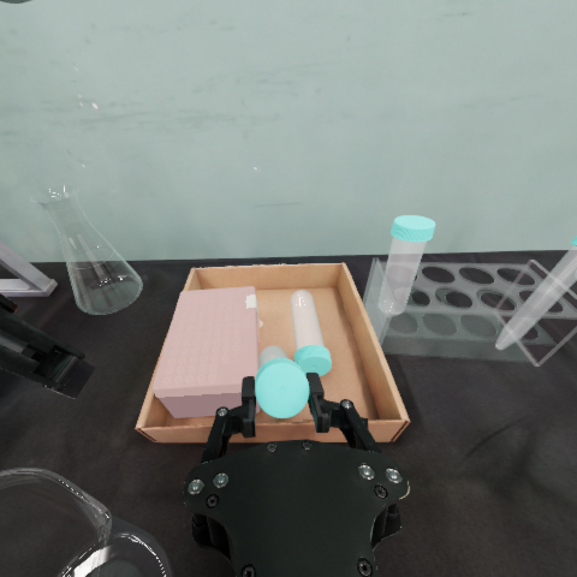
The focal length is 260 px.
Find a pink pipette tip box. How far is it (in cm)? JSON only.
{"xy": [202, 331], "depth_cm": 23.9}
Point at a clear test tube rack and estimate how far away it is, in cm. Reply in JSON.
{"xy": [471, 335], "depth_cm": 24.4}
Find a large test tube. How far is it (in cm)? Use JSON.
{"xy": [409, 256], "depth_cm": 24.4}
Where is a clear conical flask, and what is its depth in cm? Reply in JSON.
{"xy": [106, 284], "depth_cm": 32.5}
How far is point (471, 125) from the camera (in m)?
0.527
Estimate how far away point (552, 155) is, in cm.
55.5
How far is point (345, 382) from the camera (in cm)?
25.2
